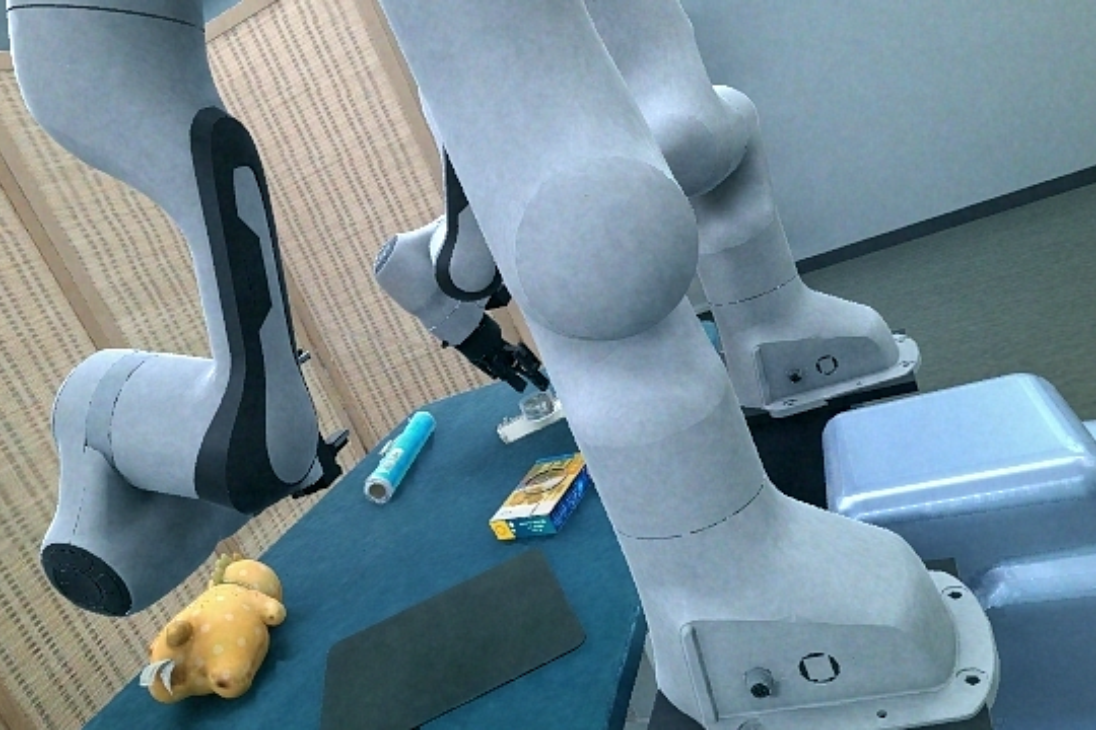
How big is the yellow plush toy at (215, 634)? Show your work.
Physical size ≈ 17.8 cm
Edge pixels: (183, 699), (253, 560)
Apparent size = √((253 - 183)² + (699 - 560)²) = 156 px
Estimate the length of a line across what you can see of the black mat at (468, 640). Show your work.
Physical size ≈ 26.3 cm
Edge pixels: (321, 711), (566, 594)
Apparent size = √((566 - 321)² + (711 - 594)²) = 272 px
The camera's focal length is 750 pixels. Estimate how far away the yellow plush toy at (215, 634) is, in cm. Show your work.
Distance from the camera = focal length · physical size / apparent size = 750 · 17.8 / 156 = 85.6 cm
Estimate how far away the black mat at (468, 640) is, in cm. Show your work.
Distance from the camera = focal length · physical size / apparent size = 750 · 26.3 / 272 = 72.5 cm
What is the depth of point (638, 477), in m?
0.470
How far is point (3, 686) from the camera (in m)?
1.089
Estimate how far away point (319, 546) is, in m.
1.154
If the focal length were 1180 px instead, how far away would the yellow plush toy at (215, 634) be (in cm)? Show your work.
Distance from the camera = focal length · physical size / apparent size = 1180 · 17.8 / 156 = 134.6 cm
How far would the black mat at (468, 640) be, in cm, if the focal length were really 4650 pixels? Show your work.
Distance from the camera = focal length · physical size / apparent size = 4650 · 26.3 / 272 = 449.6 cm
